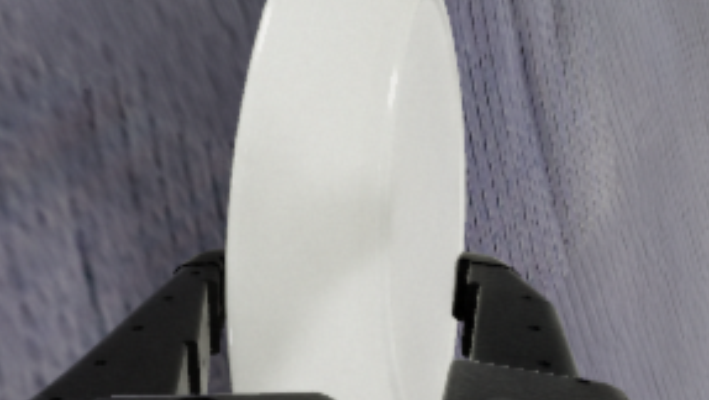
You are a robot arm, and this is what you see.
Q1. Is the camera closer to point 151,356 than to point 228,270? Yes or no?
A1. Yes.

Q2. I'd like the distance from the camera to point 18,324. Reply in plain English.
A2. Depth: 190 mm.

Q3. Point 697,122 vs point 268,282: is the first one farther from the camera? Yes or no?
A3. Yes.

Q4. Which of point 127,220 and point 705,117 is at the greater distance from the camera? Reply in plain English.
A4. Point 705,117 is the farther one.

Q5. Can you estimate how far point 228,270 is from point 268,282? Reply in plain English.
A5. Somewhere around 10 mm.

